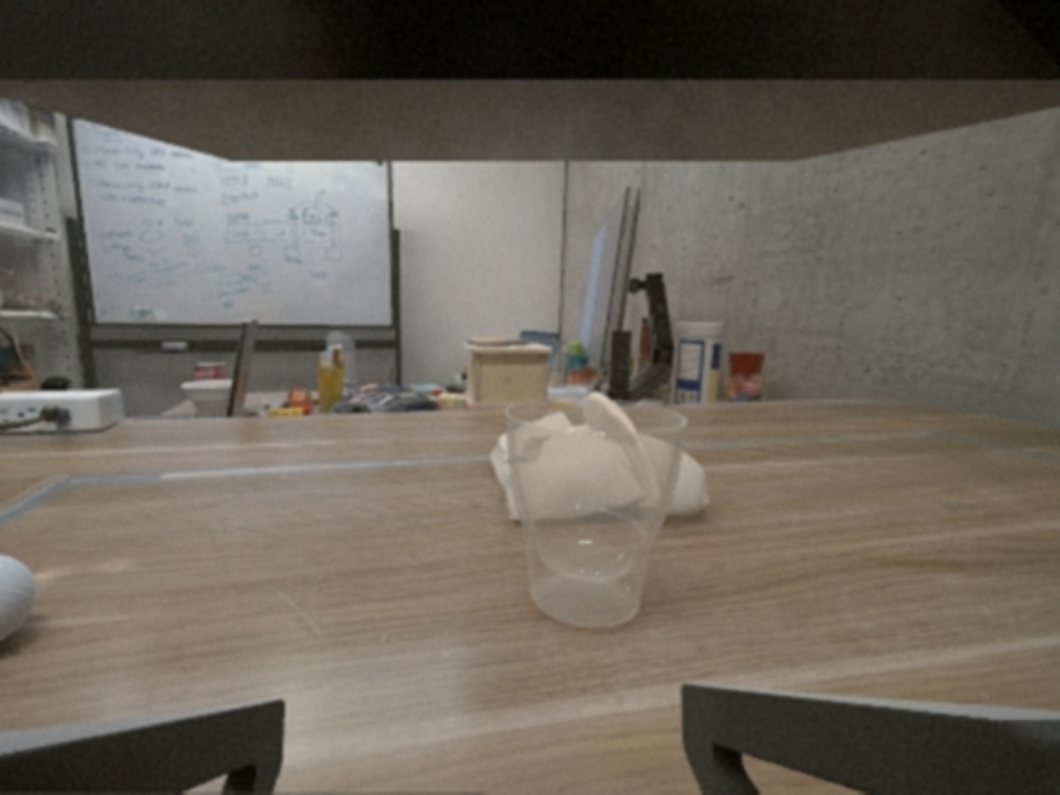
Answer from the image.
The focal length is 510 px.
Q1. Can you tell me which is farther away, the clear cup near (566, 480) or the wooden box near (491, 380)?
A1. wooden box

Q2. Can u tell how long the clear cup near (566, 480) is
In mm, please. Leave out the unit.
A2. 127

Q3. how wide would u say the clear cup near (566, 480) is
In mm, please. Leave out the unit.
A3. 71

Q4. how far apart the clear cup near (566, 480) and the wooden box near (491, 380)
In mm, please. Leave out the unit.
A4. 687

